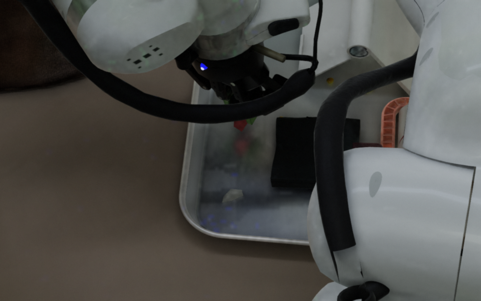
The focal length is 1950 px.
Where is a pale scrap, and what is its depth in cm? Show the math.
Location: (227, 196)
Opposite edges: (222, 198), (242, 190)
Size in the image = sqrt((242 - 222)**2 + (198 - 190)**2) = 22 px
Real size ~ 2.3 cm
Depth = focal length * real size / size in the image = 1950 * 2.3 / 22 = 203.9 cm
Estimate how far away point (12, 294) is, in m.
1.970
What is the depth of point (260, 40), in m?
1.872
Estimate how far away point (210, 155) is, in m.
2.056
